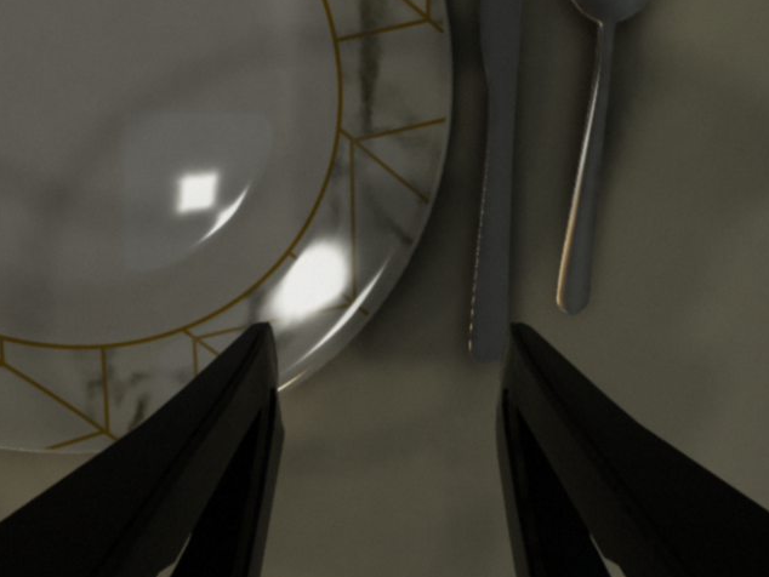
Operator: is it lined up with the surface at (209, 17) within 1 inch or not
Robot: No
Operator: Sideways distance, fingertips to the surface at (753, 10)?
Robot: Right by 5.7 inches
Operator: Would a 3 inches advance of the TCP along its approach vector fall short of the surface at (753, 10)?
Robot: Yes
